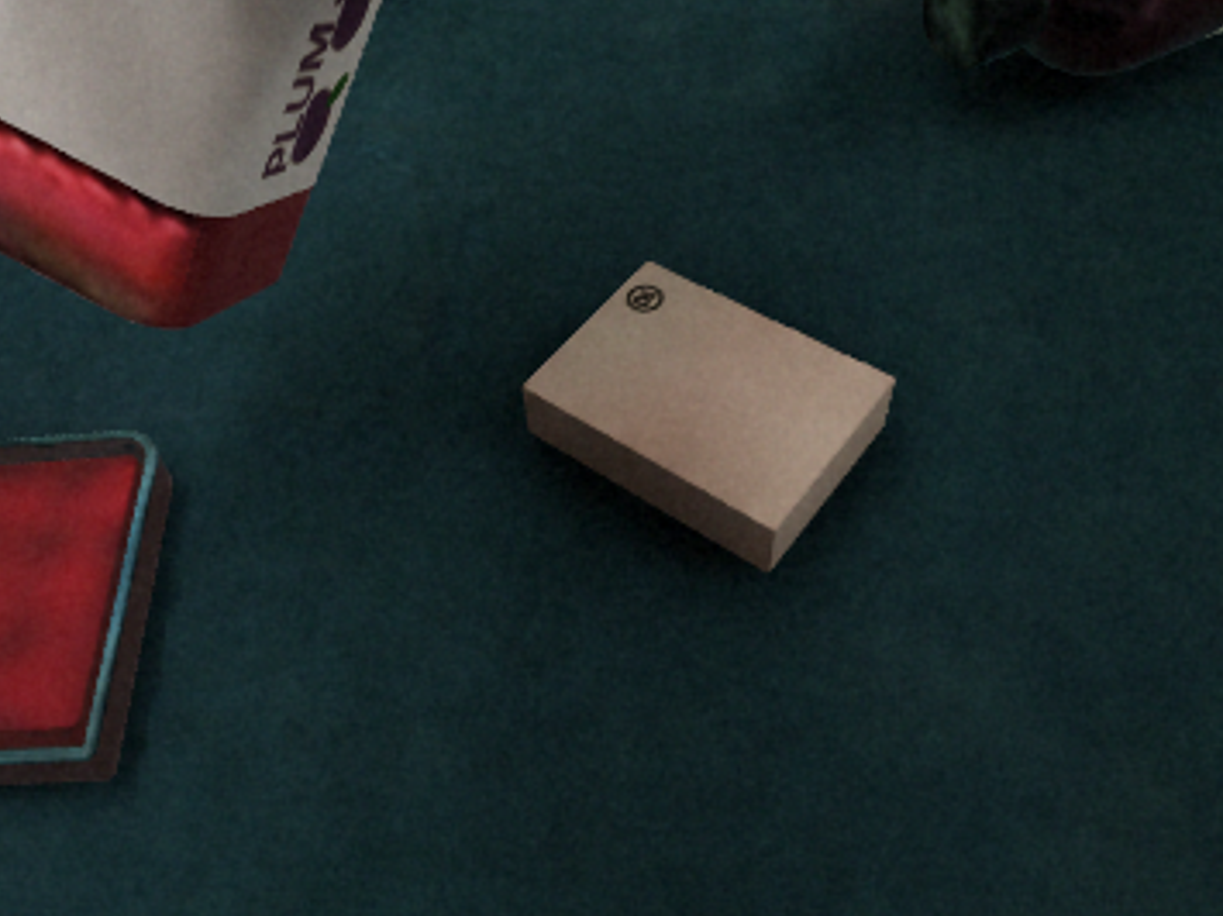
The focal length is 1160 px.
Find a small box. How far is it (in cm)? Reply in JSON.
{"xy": [625, 383], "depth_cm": 28.0}
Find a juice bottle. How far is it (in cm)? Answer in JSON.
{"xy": [156, 67], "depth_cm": 20.0}
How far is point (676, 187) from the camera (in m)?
0.349
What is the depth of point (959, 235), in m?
0.324
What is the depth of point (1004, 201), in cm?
33.0
